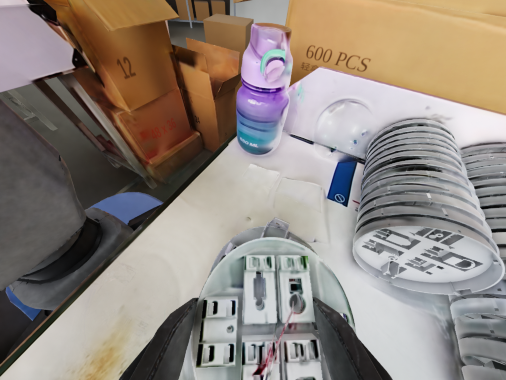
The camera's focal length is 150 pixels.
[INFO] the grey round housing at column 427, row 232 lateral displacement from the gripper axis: right 17 centimetres
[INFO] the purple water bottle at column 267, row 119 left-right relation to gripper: right
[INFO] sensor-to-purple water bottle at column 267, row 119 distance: 24 centimetres
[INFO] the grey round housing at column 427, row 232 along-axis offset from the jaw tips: 5 centimetres
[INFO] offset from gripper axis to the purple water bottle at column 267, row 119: right 2 centimetres and up 16 centimetres
